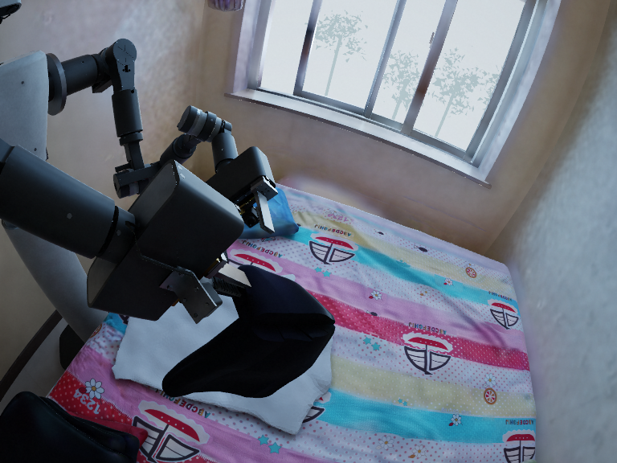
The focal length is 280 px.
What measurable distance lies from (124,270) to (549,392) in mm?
1281

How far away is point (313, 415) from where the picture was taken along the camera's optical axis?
2.030ft

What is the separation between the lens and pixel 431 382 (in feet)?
2.390

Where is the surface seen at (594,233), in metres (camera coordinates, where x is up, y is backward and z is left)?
(-0.008, -0.699, -1.134)

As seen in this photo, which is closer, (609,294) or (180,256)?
(180,256)

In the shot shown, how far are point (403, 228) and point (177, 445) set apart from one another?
3.959 feet

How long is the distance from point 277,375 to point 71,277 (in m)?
0.748

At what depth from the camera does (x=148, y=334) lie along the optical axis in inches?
26.09

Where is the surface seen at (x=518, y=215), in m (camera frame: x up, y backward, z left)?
(0.098, -1.342, -1.245)

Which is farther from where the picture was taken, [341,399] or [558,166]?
[558,166]

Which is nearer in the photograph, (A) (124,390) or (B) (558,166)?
(A) (124,390)

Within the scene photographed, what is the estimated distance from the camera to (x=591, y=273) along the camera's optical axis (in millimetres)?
669

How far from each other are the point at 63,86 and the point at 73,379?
751 millimetres

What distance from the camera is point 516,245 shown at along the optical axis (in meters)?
1.277

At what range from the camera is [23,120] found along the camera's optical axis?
349 mm

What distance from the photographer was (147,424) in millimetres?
494

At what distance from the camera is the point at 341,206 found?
1.287m
